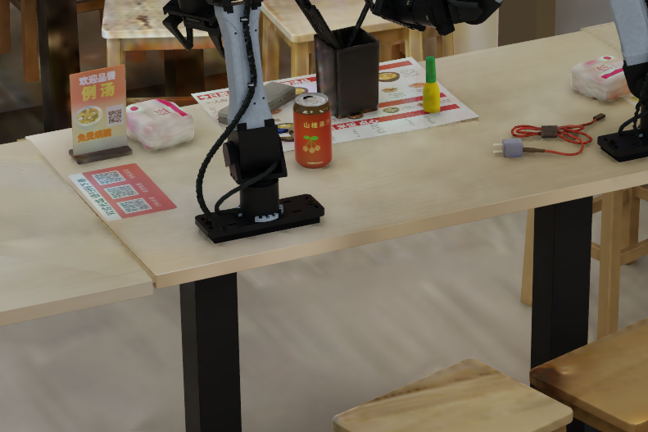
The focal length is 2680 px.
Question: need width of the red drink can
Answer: It's about 0.06 metres across.

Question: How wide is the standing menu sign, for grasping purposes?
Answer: Around 0.10 metres across.

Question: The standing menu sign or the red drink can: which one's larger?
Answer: Probably the standing menu sign.

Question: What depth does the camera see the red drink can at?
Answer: It's about 4.39 metres away.

